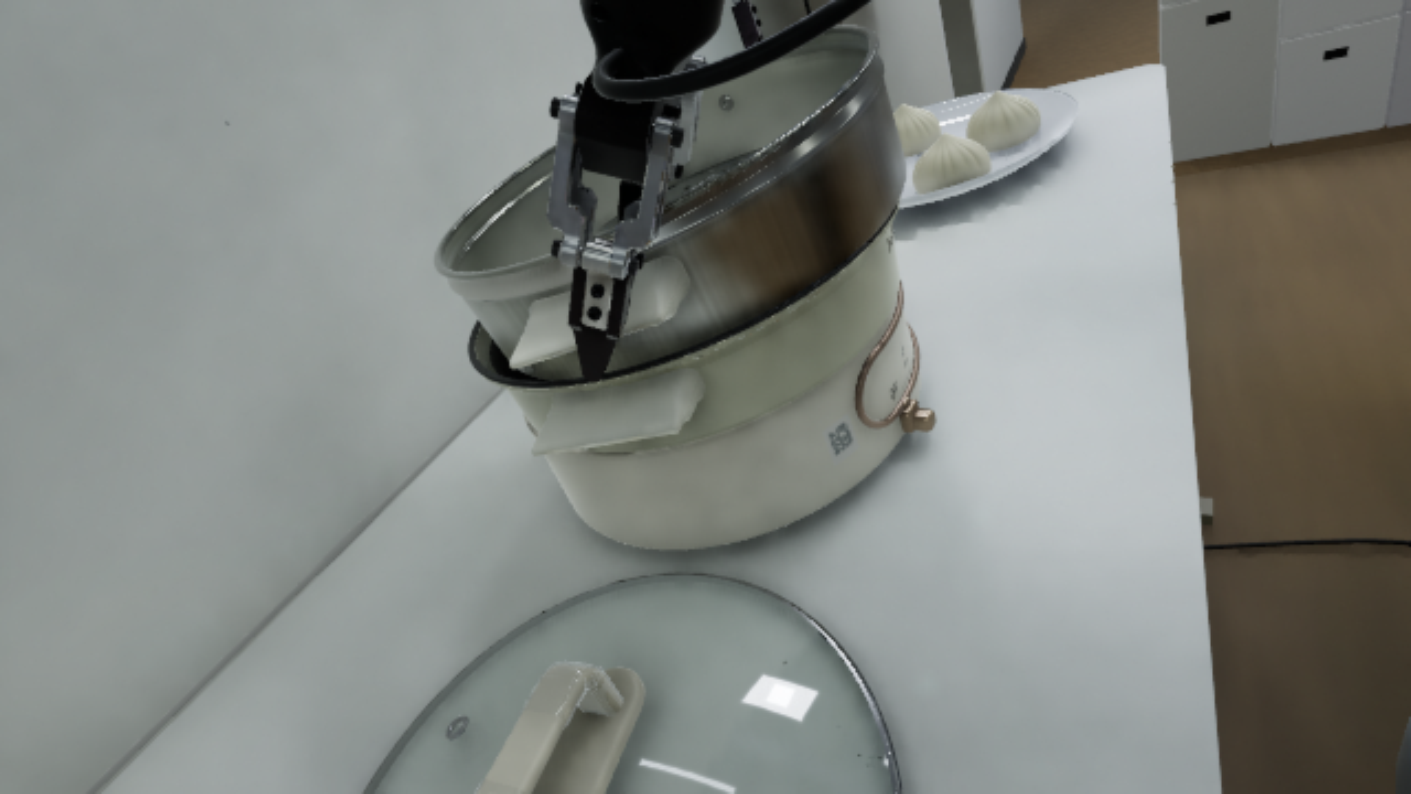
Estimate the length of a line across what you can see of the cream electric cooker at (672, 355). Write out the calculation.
Physical size: about 23.3 cm
Opposite edges: (515, 401), (899, 289)
Apparent size = sqrt((899 - 515)^2 + (401 - 289)^2) = 400 px
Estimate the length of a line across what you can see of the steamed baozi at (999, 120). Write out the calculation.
Physical size: about 6.2 cm
Opposite edges: (983, 103), (1022, 143)
Apparent size = sqrt((1022 - 983)^2 + (143 - 103)^2) = 56 px
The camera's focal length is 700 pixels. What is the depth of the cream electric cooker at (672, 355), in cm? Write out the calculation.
Depth = focal length * physical size / apparent size = 700 * 23.3 / 400 = 40.8 cm
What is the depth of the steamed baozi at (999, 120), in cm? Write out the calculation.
Depth = focal length * physical size / apparent size = 700 * 6.2 / 56 = 77.5 cm
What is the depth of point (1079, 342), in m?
0.471
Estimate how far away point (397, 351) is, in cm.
64.3
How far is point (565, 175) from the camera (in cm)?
23.3
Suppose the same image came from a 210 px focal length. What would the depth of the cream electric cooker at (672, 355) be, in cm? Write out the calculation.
Depth = focal length * physical size / apparent size = 210 * 23.3 / 400 = 12.2 cm
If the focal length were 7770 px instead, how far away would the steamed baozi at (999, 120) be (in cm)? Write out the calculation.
Depth = focal length * physical size / apparent size = 7770 * 6.2 / 56 = 860.2 cm
